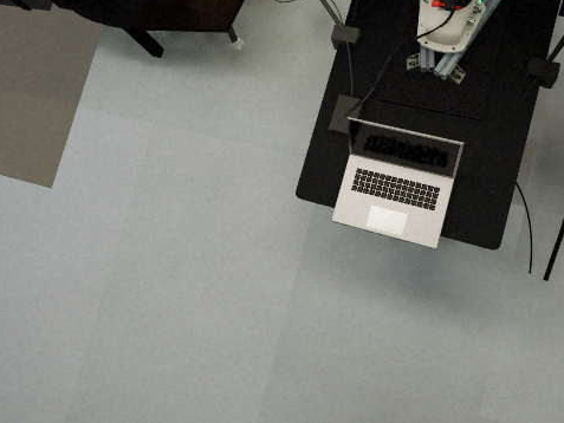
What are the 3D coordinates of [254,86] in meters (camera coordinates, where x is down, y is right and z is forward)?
(-0.546, -0.120, 2.831)

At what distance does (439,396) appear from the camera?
2.502 m

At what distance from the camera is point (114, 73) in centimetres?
298.5

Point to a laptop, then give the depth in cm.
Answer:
(406, 201), 188.1 cm

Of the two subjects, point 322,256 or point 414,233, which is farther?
point 322,256

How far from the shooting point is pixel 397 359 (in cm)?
255.1

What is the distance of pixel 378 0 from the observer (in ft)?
6.572

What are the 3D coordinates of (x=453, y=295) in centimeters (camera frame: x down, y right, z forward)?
(32.3, 65.8, 254.0)

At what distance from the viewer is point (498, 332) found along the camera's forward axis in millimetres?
2489

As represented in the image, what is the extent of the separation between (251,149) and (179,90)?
1.463 ft

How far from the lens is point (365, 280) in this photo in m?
2.617

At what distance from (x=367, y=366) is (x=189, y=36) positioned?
5.347 ft

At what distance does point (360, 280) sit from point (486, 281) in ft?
1.576

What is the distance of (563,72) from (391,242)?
95.2 cm

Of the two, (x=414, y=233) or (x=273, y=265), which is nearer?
(x=414, y=233)

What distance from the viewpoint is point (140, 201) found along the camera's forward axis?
2867mm

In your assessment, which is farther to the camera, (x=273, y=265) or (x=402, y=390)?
(x=273, y=265)

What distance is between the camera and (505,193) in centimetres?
184.5
